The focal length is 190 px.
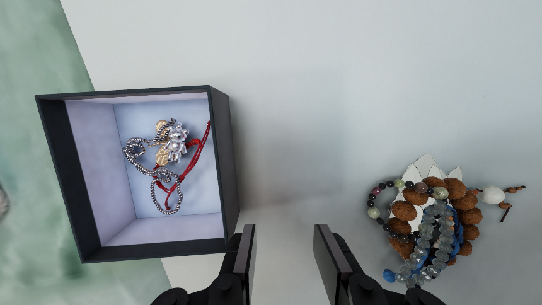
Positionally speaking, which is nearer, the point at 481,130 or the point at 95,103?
the point at 95,103

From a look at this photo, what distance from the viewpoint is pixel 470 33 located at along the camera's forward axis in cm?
16.4

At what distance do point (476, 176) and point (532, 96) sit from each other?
8.5 centimetres

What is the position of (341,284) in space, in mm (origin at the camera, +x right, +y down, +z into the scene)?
(29, 55, 79)

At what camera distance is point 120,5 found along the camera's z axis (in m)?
0.152

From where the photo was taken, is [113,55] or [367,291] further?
[113,55]

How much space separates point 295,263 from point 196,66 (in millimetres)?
224

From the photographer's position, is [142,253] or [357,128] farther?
[357,128]

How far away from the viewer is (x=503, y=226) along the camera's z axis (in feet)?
0.663

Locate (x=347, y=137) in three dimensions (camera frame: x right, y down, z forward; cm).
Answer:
(7.4, -1.5, 18.1)

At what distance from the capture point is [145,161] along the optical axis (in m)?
0.175

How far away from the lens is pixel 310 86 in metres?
0.171

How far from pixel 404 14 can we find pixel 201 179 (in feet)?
0.764

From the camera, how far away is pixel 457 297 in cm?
22.1

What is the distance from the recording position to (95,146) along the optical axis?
14.4 centimetres

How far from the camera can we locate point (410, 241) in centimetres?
18.3

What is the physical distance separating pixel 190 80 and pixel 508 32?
282mm

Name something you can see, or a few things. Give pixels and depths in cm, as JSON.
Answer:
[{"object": "brown bead bracelet", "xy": [455, 186], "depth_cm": 17.2}, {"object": "red cord bracelet", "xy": [191, 164], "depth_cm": 15.1}, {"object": "grey green bead bracelet", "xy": [433, 270], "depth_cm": 16.6}]
